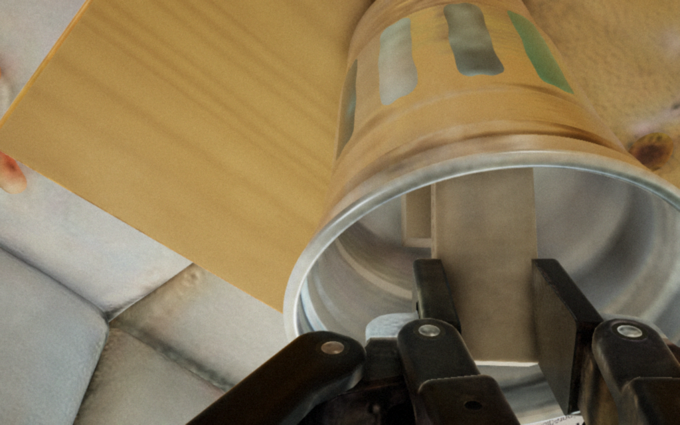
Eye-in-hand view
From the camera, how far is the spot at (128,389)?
About 1157 millimeters.
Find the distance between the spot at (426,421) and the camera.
About 96 millimeters.
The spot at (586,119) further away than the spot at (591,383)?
Yes.
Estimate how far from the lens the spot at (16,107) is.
About 261 millimeters.
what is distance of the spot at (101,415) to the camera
About 1104 millimeters.
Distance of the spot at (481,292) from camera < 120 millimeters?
No.
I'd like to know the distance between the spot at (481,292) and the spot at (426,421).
About 70 millimeters.
